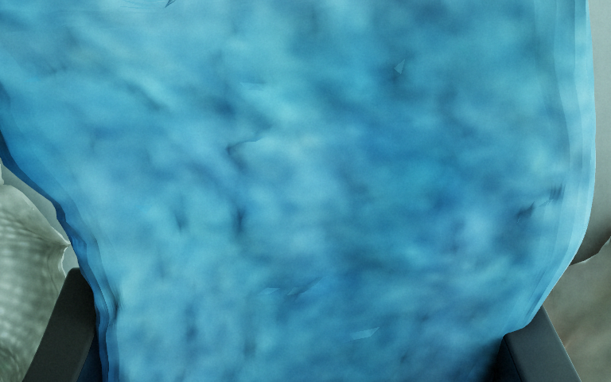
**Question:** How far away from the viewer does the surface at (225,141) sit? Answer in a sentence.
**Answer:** It's about 2.7 inches away.

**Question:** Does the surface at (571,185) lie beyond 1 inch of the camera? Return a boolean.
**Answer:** true

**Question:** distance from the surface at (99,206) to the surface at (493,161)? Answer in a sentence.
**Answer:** It's about 1.7 inches.

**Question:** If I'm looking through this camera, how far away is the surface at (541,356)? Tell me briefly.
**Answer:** Somewhere near 3.1 inches.

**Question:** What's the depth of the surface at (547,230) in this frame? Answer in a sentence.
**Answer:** That's 2.9 inches.

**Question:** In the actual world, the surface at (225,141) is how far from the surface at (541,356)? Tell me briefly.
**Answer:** ~1.9 inches

